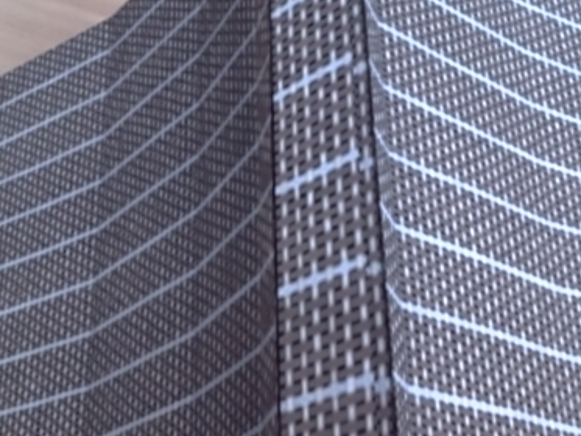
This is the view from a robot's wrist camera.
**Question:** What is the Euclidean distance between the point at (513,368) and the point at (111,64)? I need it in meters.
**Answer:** 0.138 meters.

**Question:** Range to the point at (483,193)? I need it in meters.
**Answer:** 0.169 meters.

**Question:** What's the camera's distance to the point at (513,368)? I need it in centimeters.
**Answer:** 15.5 centimeters.

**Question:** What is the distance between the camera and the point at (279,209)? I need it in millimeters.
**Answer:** 113 millimeters.

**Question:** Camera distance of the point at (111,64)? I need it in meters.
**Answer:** 0.250 meters.

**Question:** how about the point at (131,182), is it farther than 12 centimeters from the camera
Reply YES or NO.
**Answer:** YES.

